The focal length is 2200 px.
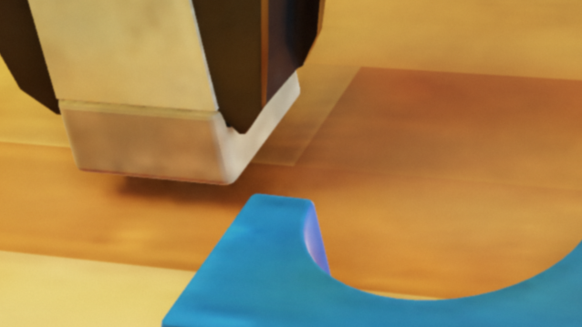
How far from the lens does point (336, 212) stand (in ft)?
1.159

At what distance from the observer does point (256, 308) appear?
0.287 meters

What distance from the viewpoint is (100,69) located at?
352 millimetres

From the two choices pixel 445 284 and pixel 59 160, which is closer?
pixel 445 284

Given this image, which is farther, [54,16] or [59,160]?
[59,160]

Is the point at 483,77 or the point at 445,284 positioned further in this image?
the point at 483,77

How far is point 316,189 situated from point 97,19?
0.046 m

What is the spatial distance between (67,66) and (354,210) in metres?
0.052

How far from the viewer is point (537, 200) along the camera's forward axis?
13.58 inches

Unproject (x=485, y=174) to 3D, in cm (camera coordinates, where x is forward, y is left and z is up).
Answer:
(35.4, -3.1, -0.2)

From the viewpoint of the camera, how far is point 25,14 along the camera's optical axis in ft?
1.163

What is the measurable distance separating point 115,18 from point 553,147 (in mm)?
74

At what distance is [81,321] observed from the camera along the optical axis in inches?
13.51

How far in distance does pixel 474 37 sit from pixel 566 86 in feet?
0.082

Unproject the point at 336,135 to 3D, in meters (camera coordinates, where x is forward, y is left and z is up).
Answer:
(0.372, -0.008, 0.005)

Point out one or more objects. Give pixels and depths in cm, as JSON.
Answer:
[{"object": "small block", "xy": [140, 135], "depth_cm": 35.5}, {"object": "beige block", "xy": [140, 29], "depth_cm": 34.3}]

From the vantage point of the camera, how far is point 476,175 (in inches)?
13.94

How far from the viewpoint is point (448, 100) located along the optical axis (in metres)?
0.374
